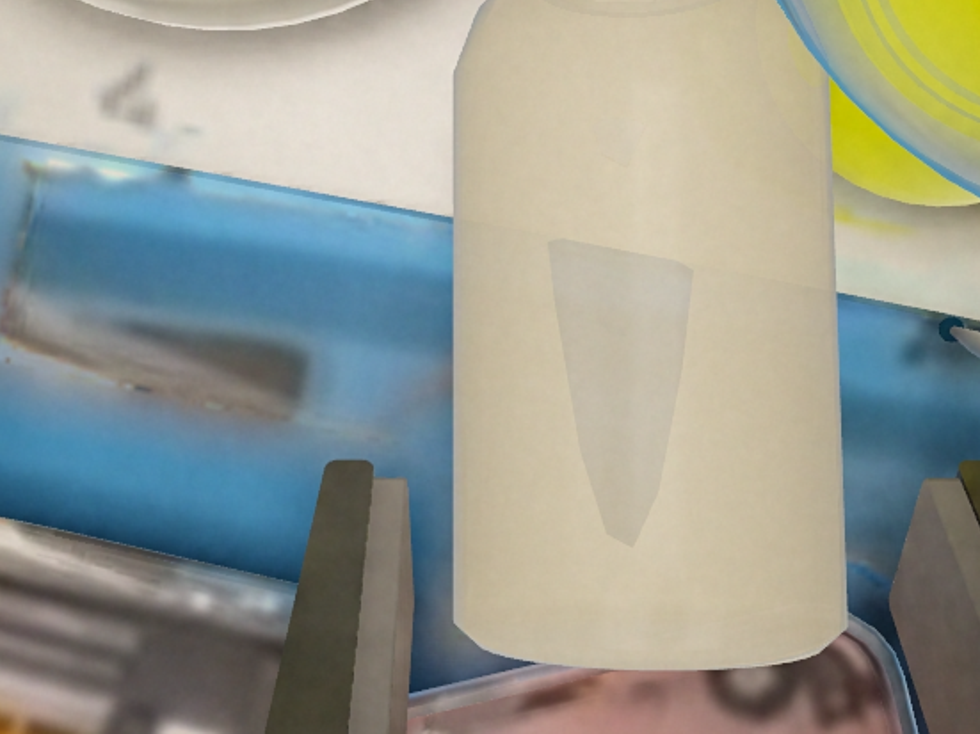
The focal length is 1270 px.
<question>With respect to the gripper, is pixel <164, 320> located on the left or on the right?</question>
<answer>Left.</answer>
<question>Where does pixel <159, 214> sit, left or right, with respect to the gripper?</question>
<answer>Left.</answer>
<question>Which side would I find pixel <335, 143> on relative to my fingers, left or right?</question>
<answer>Left.</answer>
<question>If the hand keeps moving straight where it points, how far until the fingertips are level with pixel <159, 214>? Answer in centimeters.</question>
<answer>Approximately 3.6 cm.</answer>
<question>Approach-axis distance from fingertips to pixel <335, 143>, please. Answer in centimeters.</question>
<answer>Approximately 4.3 cm.</answer>
<question>Along the direction of approach, how far does pixel <164, 320> lie ahead of the tips? Answer in centimeters.</question>
<answer>Approximately 2.8 cm.</answer>
